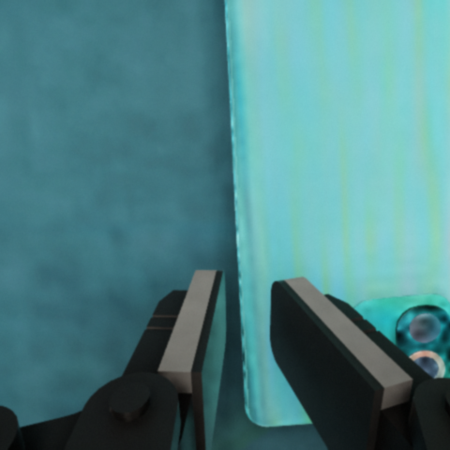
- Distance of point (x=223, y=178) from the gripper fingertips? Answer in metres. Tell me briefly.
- Point (x=223, y=178) lies roughly 0.044m from the fingertips.
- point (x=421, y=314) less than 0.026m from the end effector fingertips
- no
